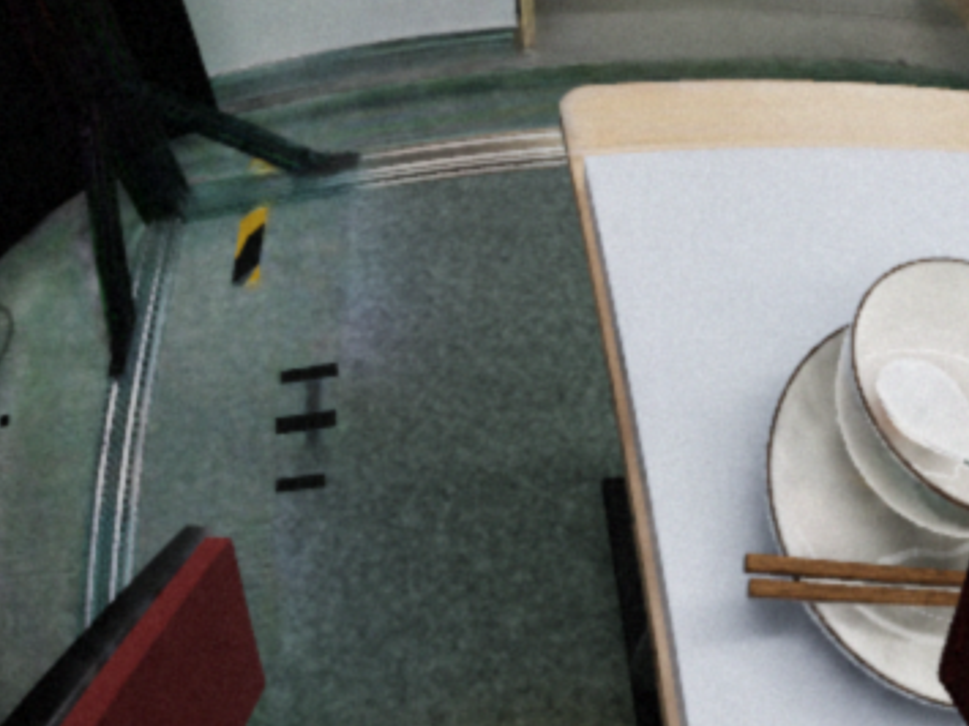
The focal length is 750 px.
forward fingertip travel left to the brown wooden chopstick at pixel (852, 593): 14.9 centimeters
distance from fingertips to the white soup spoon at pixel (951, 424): 27.1 centimeters
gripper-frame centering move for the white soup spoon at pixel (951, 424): 16.6 centimeters to the right, 4.9 centimeters down
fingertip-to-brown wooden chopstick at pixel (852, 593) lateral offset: 10.3 centimeters to the right
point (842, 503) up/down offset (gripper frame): 8.5 centimeters down
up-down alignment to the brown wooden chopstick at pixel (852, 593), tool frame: 9.4 centimeters down
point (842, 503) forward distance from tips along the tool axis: 20.6 centimeters
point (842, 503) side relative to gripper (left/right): right
